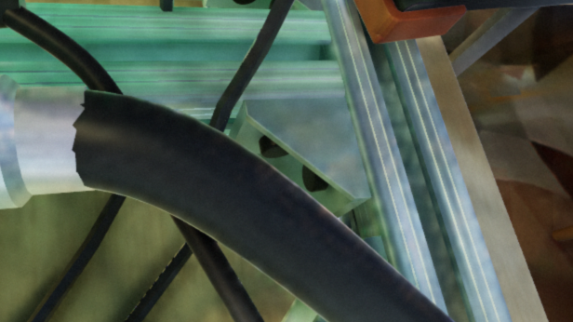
> Which object, point 415,106 or point 558,287, has more distance to the camera?
Probably point 558,287.
> Looking at this photo, what's the depth of point 365,318, in m?
0.077 m or so.
> Which has the lower depth value, point 522,138 or point 406,119?
Looks like point 406,119.
> How far do you reckon point 406,119 is from point 522,138, in m?
1.474 m or so.
> Is point 569,223 at less than 2 m from the camera?
Yes.
> please estimate depth for point 233,62
Report lengths in m.
Maybe 0.144 m.
